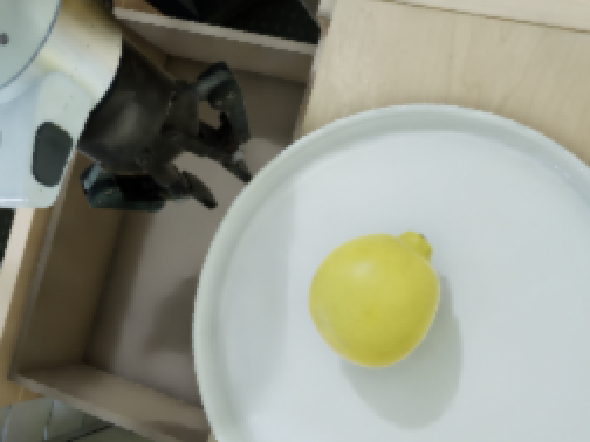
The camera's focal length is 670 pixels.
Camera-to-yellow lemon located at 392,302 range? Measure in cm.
33.1 cm.
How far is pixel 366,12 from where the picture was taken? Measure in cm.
41.9 cm.
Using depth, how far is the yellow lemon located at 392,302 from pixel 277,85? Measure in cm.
34.4 cm.
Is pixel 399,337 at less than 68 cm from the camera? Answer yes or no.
Yes.
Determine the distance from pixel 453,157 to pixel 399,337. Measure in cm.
11.5 cm.
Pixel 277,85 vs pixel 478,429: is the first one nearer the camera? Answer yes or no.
No.
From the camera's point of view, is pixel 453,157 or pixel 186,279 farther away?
Pixel 186,279.
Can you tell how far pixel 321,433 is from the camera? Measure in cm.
39.6 cm.
